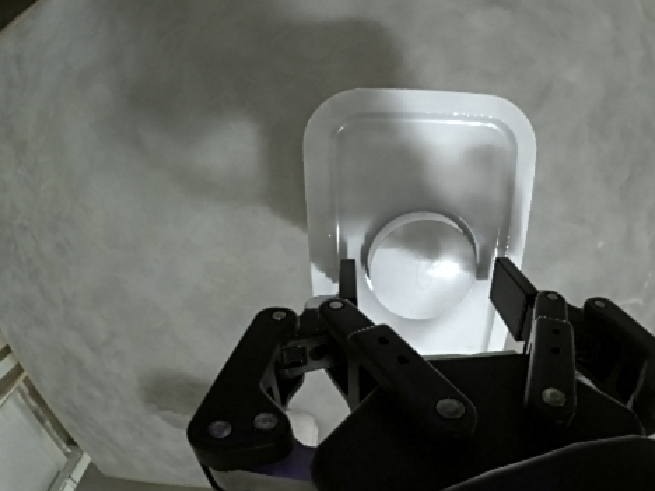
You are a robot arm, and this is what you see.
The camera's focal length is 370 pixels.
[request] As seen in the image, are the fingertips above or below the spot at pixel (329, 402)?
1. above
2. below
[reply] 1
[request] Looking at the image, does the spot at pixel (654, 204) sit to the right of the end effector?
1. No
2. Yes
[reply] 2
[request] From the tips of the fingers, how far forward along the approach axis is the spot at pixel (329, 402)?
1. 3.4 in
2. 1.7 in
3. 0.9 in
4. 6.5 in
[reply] 4
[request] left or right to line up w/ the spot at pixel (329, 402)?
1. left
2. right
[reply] 1
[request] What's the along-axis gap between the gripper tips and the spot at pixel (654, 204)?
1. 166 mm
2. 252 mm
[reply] 1
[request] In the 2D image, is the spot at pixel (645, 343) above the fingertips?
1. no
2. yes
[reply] 1
